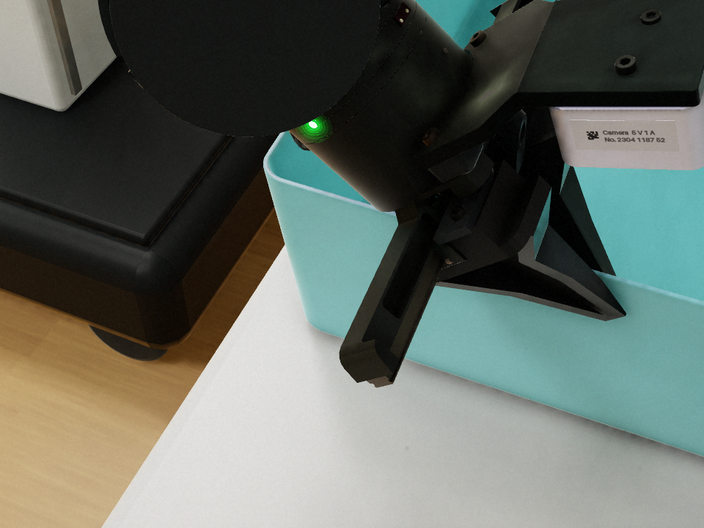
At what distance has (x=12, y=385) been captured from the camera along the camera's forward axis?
132.4 centimetres

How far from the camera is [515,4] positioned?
372 millimetres

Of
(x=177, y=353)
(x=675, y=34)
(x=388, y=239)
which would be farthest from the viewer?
(x=177, y=353)

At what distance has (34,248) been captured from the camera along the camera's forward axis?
119.6 cm

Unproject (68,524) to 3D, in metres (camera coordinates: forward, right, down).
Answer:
(1.194, -0.336, 0.309)

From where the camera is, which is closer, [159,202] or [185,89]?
[185,89]

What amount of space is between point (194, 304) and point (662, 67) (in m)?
1.02

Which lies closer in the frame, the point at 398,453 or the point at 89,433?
the point at 398,453

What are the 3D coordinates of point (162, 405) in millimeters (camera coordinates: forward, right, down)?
(1305, -246, 183)

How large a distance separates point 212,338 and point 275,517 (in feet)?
3.23

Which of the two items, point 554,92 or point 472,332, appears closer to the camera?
point 554,92

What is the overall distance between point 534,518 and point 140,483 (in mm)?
162

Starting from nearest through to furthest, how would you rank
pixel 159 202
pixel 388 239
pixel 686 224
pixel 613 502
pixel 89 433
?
pixel 388 239, pixel 613 502, pixel 686 224, pixel 159 202, pixel 89 433

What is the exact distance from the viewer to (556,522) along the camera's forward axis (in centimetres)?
40.5

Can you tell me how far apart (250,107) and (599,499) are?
0.25 m

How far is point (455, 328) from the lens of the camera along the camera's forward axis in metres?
0.42

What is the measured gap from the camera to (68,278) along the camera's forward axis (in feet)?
3.96

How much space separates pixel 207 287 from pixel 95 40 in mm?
357

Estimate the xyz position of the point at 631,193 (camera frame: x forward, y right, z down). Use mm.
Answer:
(525, 146, -37)

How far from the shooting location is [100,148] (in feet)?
4.12

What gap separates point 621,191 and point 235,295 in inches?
37.63

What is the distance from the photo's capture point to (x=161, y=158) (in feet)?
4.08

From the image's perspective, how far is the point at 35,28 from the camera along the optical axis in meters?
1.20
